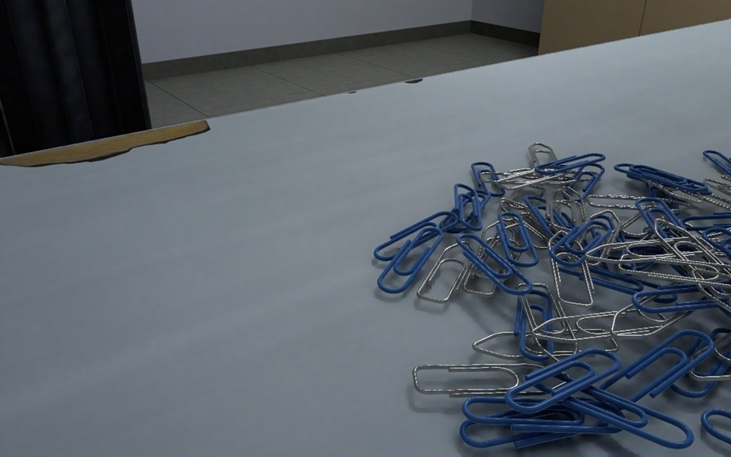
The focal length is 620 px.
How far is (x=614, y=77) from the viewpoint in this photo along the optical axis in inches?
13.07

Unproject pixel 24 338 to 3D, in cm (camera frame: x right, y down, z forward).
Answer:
(-7.2, 2.3, 13.1)

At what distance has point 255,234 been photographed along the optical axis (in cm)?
17.3

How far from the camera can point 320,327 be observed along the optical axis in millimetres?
135

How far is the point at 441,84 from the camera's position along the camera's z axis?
12.51 inches

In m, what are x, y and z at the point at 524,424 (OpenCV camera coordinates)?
(0.027, 0.033, 0.104)

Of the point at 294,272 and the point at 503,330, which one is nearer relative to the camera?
the point at 503,330

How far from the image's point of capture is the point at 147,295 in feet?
0.477

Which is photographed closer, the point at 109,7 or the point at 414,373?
the point at 414,373

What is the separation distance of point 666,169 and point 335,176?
11.6cm

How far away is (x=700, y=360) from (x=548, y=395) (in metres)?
0.029

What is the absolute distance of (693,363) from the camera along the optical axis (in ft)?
0.380

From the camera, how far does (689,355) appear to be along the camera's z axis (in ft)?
0.407

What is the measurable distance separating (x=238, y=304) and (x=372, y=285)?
0.105 feet

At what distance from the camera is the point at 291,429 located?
0.109m

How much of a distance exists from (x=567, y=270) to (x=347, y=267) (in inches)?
2.09

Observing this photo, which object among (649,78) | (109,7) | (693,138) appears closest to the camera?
(693,138)
